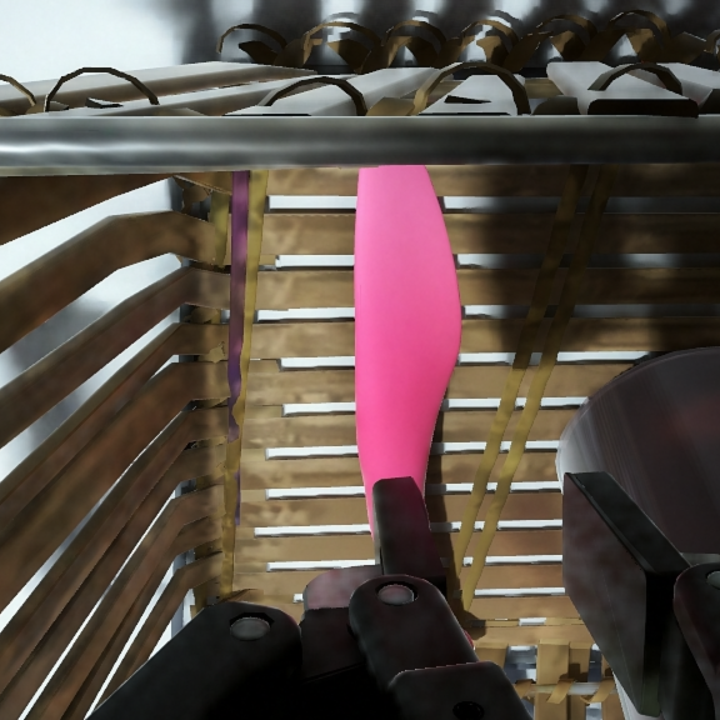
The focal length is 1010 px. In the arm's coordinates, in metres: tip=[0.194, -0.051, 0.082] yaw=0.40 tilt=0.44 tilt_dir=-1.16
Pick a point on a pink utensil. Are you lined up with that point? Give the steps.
Pink utensil: pixel (429, 334)
Going straight down, the gripper lands at: (440, 314)
Offset right in the image ≈ -0.003 m
Offset up in the image ≈ -0.004 m
Image right, in the arm's axes = (cos(yaw), sin(yaw)) = (cos(0.40), sin(0.40)) = (0.921, 0.389)
Image up, in the arm's axes = (-sin(yaw), cos(yaw)) = (-0.389, 0.921)
Move = offset right * image right + offset up * image up = -0.003 * (0.921, 0.389) + (-0.004) * (-0.389, 0.921) = (-0.001, -0.005) m
New position = tip + move = (0.194, -0.051) + (-0.001, -0.005) = (0.193, -0.056) m
Distance to move = sqrt((-0.001)^2 + (-0.005)^2) = 0.005 m
Lined up (within 0.02 m)? 0.005 < 0.02, so yes
